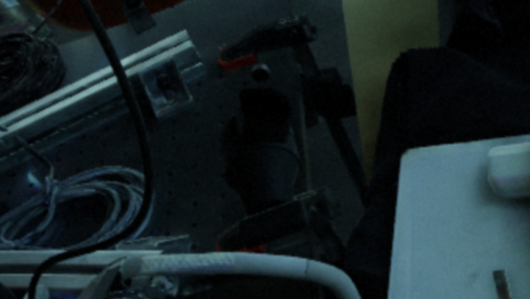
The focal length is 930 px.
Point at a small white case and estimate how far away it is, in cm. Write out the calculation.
Position in the image: (522, 182)
Edge pixels: (519, 144), (525, 197)
Apparent size = √((525 - 519)² + (197 - 144)²) = 53 px
Actual size ≈ 4.4 cm
Depth = focal length × actual size / apparent size = 930 × 4.4 / 53 = 77.2 cm
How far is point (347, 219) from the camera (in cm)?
180.0
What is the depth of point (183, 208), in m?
0.822
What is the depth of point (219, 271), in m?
0.698
